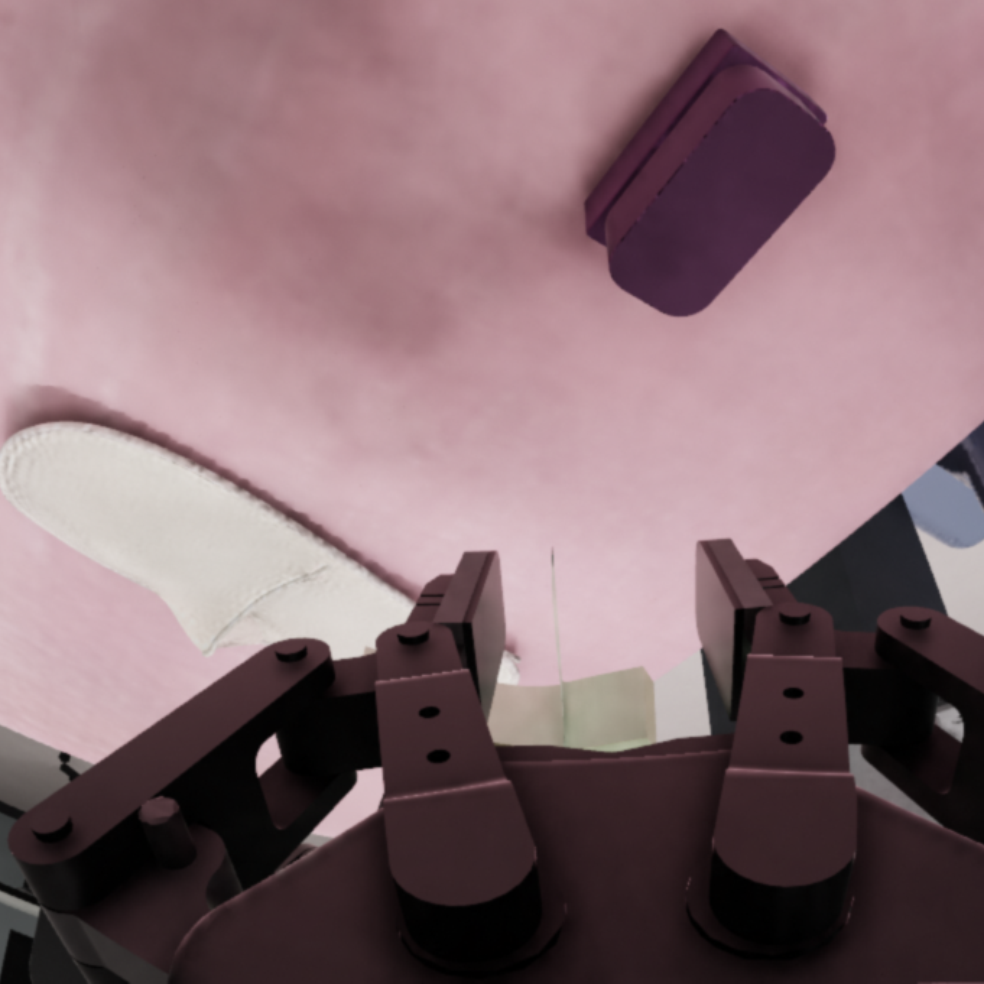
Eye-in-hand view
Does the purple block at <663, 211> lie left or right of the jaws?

Easy: right.

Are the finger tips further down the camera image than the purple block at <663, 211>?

Yes.

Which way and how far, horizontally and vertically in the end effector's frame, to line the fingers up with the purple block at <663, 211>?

Shift 1.5 cm right and 8.0 cm up.

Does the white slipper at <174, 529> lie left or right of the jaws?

Easy: left.

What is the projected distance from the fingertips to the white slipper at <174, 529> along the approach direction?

Around 11.8 cm forward.

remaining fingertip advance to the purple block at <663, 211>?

The purple block at <663, 211> is 2.6 cm ahead.

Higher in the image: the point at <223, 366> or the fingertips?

The point at <223, 366> is higher in the image.

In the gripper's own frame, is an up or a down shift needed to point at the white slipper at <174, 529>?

It's down.

